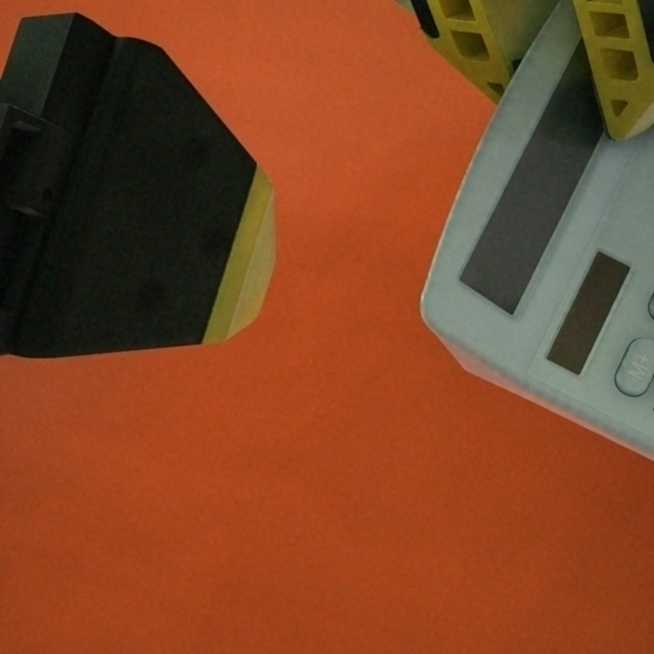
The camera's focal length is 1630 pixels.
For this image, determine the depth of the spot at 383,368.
55.2 centimetres

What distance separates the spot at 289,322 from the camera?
56.2 centimetres

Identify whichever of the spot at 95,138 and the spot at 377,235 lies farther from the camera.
the spot at 377,235

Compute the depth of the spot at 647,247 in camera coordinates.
43.2 centimetres

